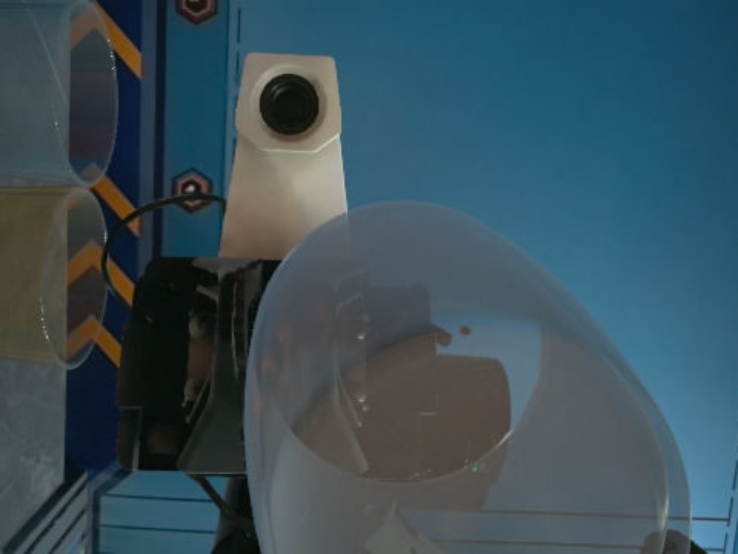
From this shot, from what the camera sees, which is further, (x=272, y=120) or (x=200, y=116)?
(x=200, y=116)

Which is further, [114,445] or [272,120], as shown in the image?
[114,445]

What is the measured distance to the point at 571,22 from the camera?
0.72 m

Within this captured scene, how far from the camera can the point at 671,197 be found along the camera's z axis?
752 mm

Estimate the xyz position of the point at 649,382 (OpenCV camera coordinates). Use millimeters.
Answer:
(314, 118, 781)

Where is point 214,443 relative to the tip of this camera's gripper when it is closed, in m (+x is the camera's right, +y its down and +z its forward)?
(-0.033, 0.004, 0.086)

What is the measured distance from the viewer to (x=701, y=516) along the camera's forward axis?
80.6 cm

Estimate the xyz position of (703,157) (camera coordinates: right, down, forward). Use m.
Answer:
(0.356, -0.127, 0.747)

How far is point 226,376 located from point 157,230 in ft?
2.01

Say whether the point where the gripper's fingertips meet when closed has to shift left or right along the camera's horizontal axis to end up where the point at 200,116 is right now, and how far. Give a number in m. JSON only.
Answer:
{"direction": "left", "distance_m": 0.170}

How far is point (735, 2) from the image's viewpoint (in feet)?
2.39

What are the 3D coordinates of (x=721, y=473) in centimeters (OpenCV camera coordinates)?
(40.2, 22.4, 79.9)

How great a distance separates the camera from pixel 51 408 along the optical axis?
64.0 cm

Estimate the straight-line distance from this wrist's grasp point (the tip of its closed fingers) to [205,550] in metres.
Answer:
0.76

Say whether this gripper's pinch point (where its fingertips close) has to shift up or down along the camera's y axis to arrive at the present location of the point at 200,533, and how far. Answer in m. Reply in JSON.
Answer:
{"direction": "down", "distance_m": 0.251}

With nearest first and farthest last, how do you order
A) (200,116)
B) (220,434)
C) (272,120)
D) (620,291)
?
(220,434) → (272,120) → (200,116) → (620,291)

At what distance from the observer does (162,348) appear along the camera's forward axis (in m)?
0.22

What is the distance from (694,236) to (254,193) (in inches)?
25.59

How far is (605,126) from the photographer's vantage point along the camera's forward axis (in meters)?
0.74

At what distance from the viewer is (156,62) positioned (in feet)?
2.32

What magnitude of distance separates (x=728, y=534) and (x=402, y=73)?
0.64m

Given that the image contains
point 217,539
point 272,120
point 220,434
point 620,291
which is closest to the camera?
point 220,434

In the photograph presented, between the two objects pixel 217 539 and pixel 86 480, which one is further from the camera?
pixel 86 480

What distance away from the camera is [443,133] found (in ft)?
2.40

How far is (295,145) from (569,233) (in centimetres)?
58.0

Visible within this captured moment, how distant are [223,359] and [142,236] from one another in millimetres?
623

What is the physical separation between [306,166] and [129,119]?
0.54 metres
